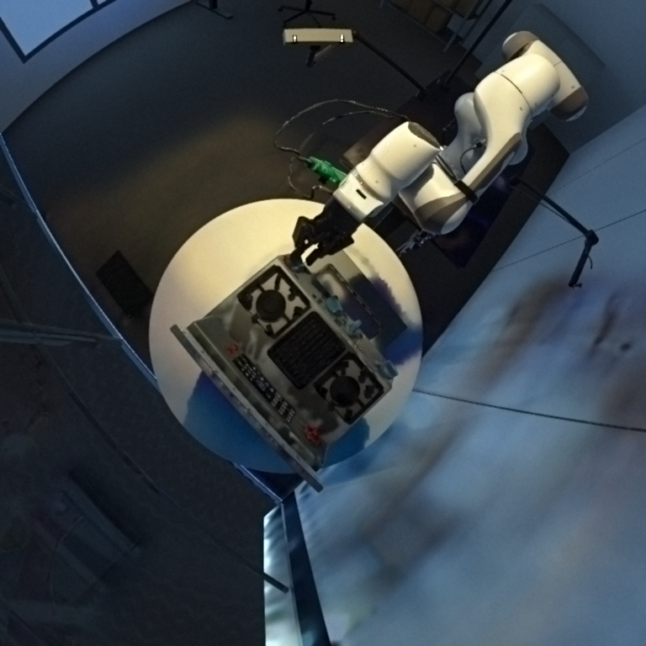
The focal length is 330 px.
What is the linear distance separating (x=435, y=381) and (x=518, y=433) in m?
0.848

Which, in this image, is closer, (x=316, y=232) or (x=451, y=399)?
(x=316, y=232)

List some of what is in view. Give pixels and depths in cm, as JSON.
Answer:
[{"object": "grey toy oven", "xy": [295, 362], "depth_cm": 64.3}]

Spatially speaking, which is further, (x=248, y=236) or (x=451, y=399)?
(x=451, y=399)

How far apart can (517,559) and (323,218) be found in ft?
2.906

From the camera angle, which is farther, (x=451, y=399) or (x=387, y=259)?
(x=451, y=399)

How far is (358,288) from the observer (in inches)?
39.96

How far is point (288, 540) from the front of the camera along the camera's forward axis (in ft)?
4.927

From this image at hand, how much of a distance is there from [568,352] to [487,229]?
22.66 inches

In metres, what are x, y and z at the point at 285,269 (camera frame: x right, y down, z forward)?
(-0.076, -0.109, 0.662)

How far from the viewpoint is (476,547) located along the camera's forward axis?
67.6cm

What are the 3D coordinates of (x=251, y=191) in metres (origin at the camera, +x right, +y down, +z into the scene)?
(-0.503, -0.932, 2.165)

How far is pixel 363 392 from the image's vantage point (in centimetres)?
68.7

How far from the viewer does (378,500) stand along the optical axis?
48.43 inches

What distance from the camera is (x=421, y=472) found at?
46.43 inches

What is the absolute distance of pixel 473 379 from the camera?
1436 millimetres

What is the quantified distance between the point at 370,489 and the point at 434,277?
158.0 cm

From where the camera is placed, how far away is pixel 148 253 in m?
2.008
